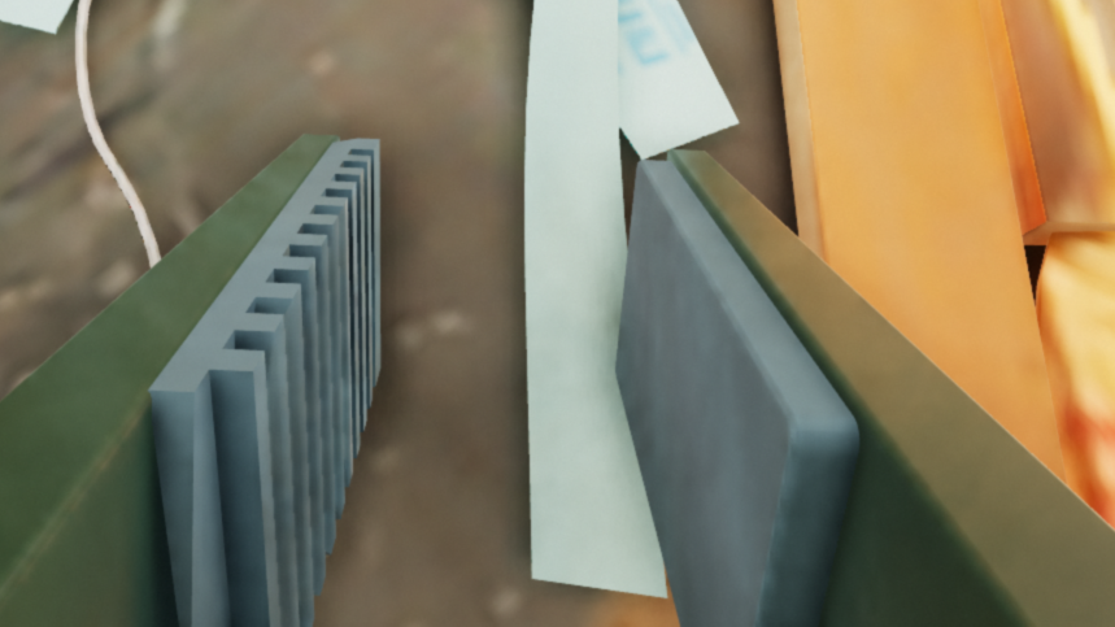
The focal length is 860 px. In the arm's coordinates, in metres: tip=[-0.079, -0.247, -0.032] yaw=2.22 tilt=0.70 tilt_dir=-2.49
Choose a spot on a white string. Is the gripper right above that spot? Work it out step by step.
White string: at (142, 213)
Where the gripper would land: (494, 304)
Gap right in the image ≈ -0.042 m
Gap up in the image ≈ 0.008 m
Image right, in the arm's axes = (cos(yaw), sin(yaw)) = (cos(2.22), sin(2.22)) = (-0.605, 0.797)
Image up, in the arm's axes = (-sin(yaw), cos(yaw)) = (-0.797, -0.605)
Move = gap right · image right + gap up · image up = -0.042 · (-0.605, 0.797) + 0.008 · (-0.797, -0.605) = (0.019, -0.038) m
Target = tip + move = (-0.079, -0.247) + (0.019, -0.038) = (-0.060, -0.285) m
Distance to move = √(0.019² + (-0.038)²) = 0.042 m
Lined up (within 0.02 m)? 0.042 ≥ 0.02, so no
